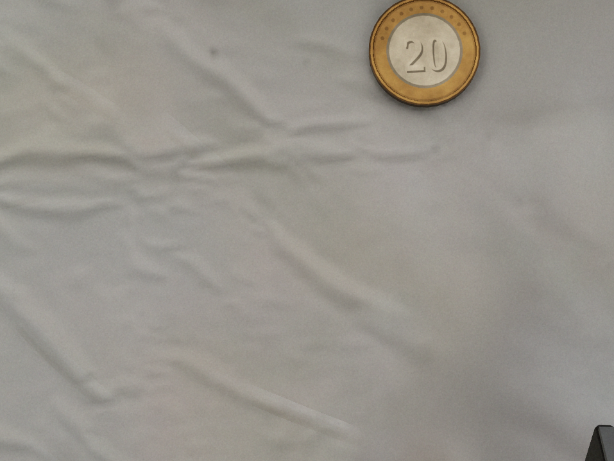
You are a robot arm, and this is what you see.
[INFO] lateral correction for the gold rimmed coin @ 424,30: right
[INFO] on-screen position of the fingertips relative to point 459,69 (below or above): below
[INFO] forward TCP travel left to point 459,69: 120 mm
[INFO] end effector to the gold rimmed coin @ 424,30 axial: 127 mm
